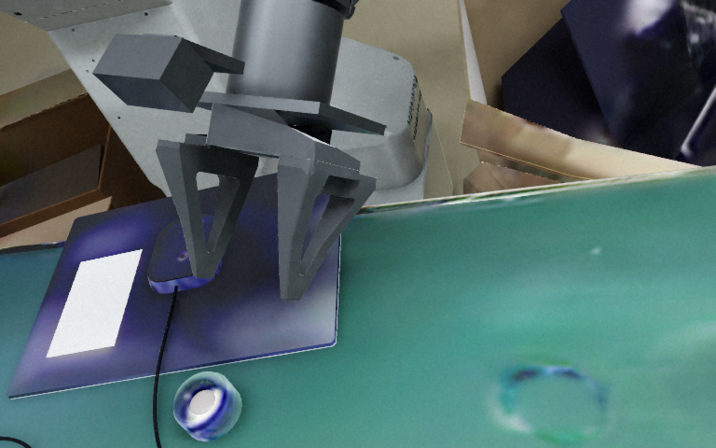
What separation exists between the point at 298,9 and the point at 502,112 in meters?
0.338

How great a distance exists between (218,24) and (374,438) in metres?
0.665

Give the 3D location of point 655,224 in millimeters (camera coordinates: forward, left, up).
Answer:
(429, -174, 0)

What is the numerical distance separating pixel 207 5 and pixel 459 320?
0.619 m

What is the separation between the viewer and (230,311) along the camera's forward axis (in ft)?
1.574

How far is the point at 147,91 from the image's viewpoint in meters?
0.317

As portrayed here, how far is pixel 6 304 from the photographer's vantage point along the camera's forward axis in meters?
0.561

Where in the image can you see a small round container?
(205, 399)

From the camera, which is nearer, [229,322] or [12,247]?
[229,322]

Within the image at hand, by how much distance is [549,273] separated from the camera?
42.9 cm

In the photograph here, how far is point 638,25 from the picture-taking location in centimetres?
93.2

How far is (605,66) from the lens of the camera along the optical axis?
0.915m

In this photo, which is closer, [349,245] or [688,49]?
[349,245]

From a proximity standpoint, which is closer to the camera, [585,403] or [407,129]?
[585,403]

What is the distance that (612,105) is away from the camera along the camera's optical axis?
91.0 cm

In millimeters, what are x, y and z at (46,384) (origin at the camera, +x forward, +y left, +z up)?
(486, 207, -106)

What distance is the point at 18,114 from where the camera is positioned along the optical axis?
60.79 inches

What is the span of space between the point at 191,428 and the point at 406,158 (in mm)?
836
